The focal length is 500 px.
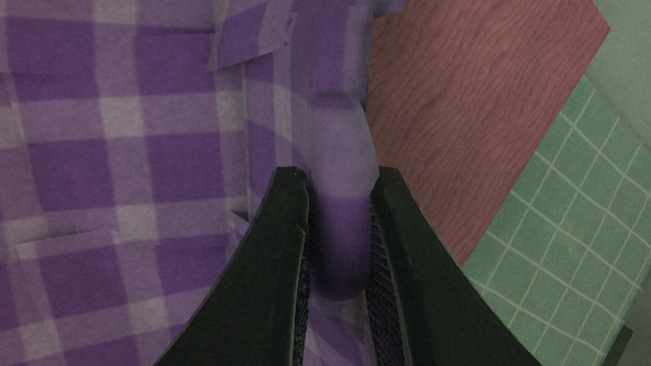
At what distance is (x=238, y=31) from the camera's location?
163mm

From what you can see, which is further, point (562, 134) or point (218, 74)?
point (562, 134)

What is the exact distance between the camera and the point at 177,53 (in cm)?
17.3

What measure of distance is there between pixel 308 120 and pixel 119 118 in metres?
0.10

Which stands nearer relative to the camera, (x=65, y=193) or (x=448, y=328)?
(x=448, y=328)

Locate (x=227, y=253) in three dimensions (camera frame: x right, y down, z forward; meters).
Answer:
(-0.040, 0.028, 0.202)

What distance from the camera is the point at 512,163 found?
290 mm

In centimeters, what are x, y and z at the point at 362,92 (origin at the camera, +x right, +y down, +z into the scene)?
(0.8, -1.9, 10.3)

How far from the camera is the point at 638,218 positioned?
51.0 centimetres

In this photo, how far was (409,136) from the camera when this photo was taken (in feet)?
0.83

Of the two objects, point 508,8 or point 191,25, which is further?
point 508,8

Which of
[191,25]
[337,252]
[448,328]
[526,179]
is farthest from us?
[526,179]

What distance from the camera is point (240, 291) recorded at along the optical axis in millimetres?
69

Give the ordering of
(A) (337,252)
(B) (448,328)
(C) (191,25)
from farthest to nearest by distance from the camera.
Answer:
(C) (191,25) > (A) (337,252) > (B) (448,328)

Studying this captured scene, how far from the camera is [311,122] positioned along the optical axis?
0.326 ft

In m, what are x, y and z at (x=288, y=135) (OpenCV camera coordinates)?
(-0.010, -0.013, 0.140)

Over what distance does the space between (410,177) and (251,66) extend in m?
0.12

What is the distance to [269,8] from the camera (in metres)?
0.15

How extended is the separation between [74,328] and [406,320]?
16.8cm

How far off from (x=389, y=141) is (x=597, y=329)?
40.0 centimetres

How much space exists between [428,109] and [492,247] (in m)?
0.21

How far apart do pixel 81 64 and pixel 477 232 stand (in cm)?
21.8

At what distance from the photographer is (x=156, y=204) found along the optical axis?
187 mm
